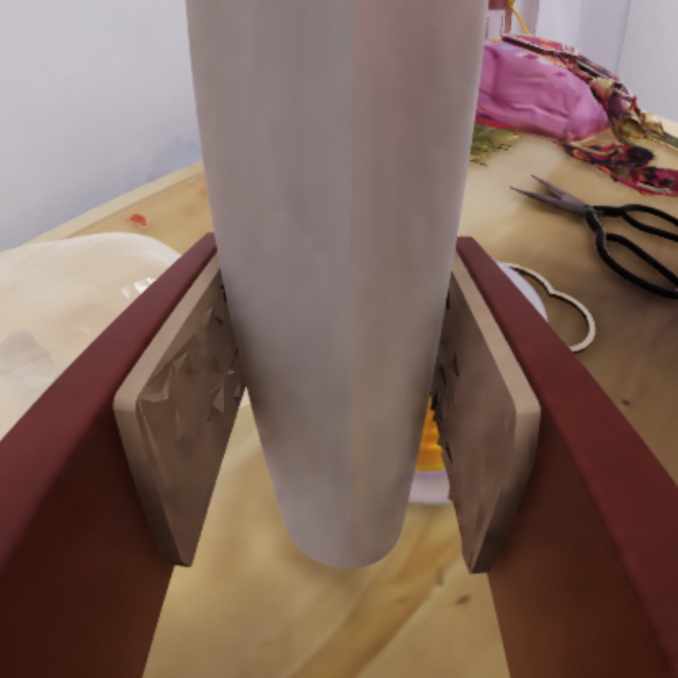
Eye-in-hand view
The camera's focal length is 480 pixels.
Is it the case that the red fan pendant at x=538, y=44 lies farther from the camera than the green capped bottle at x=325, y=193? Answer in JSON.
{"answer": true}
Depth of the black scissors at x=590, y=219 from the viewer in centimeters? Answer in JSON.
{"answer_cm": 28.8}
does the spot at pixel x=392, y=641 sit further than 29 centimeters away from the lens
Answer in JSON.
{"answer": false}
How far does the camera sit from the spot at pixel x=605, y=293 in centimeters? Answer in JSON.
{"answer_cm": 24.4}
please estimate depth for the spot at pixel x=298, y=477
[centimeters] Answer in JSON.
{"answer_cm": 6.9}
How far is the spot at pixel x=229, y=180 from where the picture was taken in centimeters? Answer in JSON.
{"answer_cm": 3.8}
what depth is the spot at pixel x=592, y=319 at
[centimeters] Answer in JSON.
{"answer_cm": 22.5}
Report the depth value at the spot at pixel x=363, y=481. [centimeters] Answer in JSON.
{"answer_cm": 6.6}
